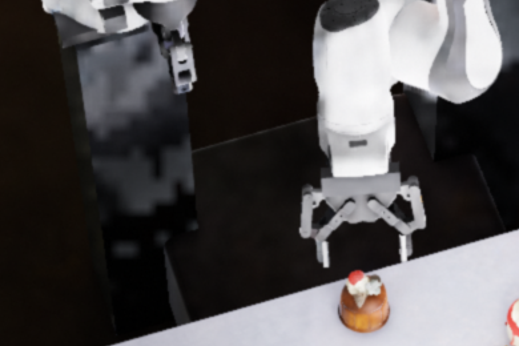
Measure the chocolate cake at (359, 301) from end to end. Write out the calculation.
Actual size ≈ 5.7 cm
Endpoints: (339, 301), (387, 301)
Apparent size = 387 - 339 = 48 px
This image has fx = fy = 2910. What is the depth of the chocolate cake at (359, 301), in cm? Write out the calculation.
Depth = focal length · actual size / apparent size = 2910 · 5.7 / 48 = 345.6 cm
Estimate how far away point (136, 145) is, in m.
3.99
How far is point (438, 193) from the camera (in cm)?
422.4
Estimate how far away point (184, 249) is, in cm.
420.6
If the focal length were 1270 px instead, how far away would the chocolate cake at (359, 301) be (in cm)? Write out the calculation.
Depth = focal length · actual size / apparent size = 1270 · 5.7 / 48 = 150.8 cm
